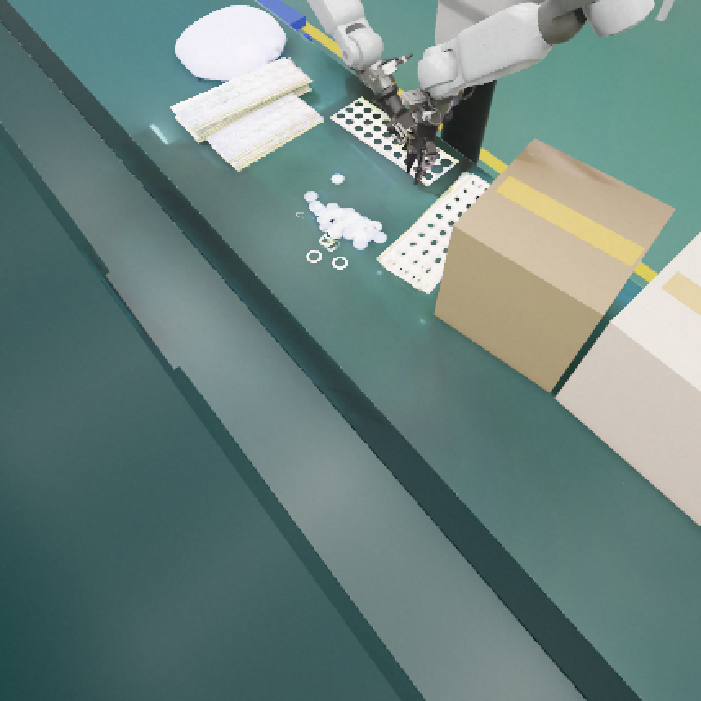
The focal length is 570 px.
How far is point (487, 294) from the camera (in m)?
1.035
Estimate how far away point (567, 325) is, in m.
0.941
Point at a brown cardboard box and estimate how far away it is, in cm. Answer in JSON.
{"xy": [515, 291], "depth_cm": 97.4}
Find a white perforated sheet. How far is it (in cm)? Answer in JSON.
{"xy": [389, 254], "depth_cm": 129.5}
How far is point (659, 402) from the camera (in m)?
0.880
